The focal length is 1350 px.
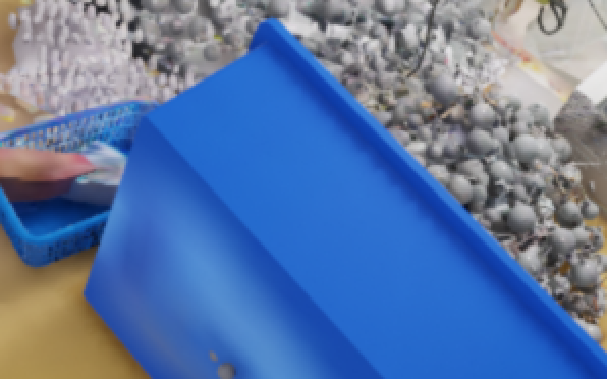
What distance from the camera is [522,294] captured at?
1.345 meters

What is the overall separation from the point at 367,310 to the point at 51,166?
54.2 cm

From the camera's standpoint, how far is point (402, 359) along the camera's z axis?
127.2cm

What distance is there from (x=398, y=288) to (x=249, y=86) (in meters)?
0.266

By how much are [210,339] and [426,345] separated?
10.62 inches

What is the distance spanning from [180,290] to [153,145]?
0.178 m

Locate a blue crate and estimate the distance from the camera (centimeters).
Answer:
(349, 318), 128.1 centimeters

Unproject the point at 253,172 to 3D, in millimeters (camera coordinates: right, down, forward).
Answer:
(-50, -17, 1346)

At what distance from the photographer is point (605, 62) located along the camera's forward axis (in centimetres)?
197.5

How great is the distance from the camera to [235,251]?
4.399ft

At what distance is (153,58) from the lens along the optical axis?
1.865m

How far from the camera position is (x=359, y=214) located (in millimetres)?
1352

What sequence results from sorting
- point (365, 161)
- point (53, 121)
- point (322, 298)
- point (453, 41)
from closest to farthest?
point (322, 298) < point (365, 161) < point (53, 121) < point (453, 41)

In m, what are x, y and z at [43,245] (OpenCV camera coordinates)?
(-0.308, 0.067, 1.592)

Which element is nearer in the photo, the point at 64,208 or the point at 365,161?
the point at 365,161

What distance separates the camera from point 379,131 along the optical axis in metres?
1.396

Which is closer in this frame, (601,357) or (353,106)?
(601,357)

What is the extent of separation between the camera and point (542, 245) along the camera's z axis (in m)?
1.756
